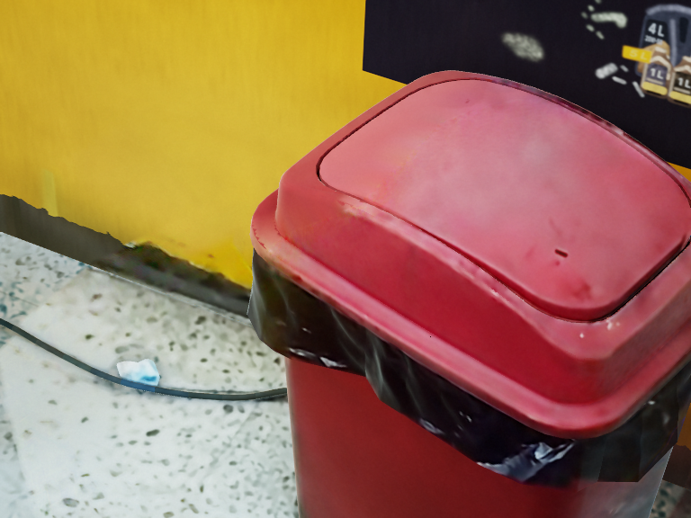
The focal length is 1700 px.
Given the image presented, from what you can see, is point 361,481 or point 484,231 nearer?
point 484,231

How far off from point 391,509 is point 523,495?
217mm

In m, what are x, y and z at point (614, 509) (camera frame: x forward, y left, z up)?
(1.640, -0.259, -0.241)

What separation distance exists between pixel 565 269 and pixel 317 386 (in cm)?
34.4

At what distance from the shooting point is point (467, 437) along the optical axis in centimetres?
148.4

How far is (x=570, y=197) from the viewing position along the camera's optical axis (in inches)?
59.27

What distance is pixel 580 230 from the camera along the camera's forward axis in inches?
58.35

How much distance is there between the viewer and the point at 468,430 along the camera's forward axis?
1.480 metres

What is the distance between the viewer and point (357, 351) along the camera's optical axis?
5.129 ft

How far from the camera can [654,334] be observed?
1.472 m

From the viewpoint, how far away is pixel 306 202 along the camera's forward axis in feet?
5.049

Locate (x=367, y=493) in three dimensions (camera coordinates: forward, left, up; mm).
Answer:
(1745, -23, -240)

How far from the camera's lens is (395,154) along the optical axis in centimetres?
155.3

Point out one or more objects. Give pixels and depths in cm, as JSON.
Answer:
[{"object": "black cable", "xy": [205, 397], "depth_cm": 204.5}, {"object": "red trash bin", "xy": [480, 290], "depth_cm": 143.4}]

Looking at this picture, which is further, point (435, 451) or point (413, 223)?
point (435, 451)

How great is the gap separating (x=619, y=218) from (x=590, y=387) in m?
0.164

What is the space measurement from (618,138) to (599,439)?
292mm

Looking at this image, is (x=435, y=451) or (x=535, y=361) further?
(x=435, y=451)
